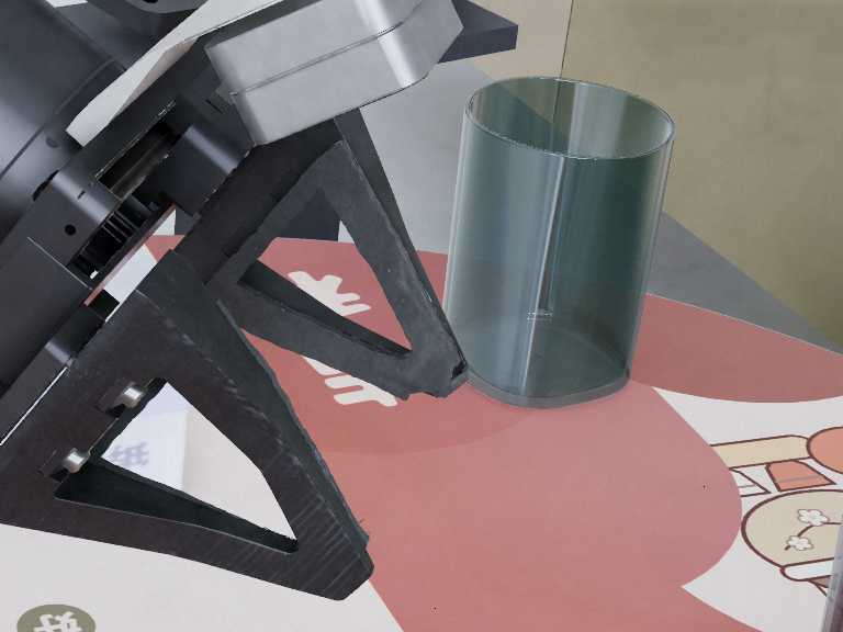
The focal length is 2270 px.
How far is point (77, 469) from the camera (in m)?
0.458
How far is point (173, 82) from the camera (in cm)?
50.1
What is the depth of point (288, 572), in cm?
47.3
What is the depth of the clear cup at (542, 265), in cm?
75.9
